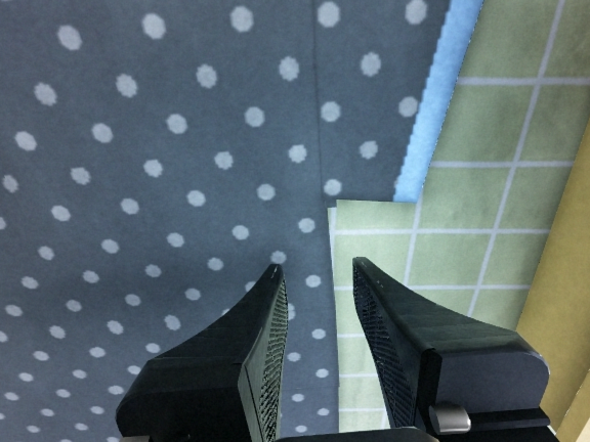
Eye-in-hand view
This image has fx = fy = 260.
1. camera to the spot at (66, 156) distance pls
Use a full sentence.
The range from the camera to the spot at (66, 156) is 12.9 cm.
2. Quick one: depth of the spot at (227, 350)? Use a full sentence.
From the lens, the spot at (227, 350) is about 5.8 cm away.
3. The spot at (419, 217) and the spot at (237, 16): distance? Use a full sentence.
As the crow flies, the spot at (419, 217) to the spot at (237, 16) is 12.8 cm.
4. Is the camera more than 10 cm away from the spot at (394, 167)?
Yes
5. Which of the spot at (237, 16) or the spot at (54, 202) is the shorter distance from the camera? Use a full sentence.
Of the spot at (237, 16) and the spot at (54, 202), nearest the camera position is the spot at (237, 16).
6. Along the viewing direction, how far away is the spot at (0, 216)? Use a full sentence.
The camera is separated from the spot at (0, 216) by 14.2 cm.
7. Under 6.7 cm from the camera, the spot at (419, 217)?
No
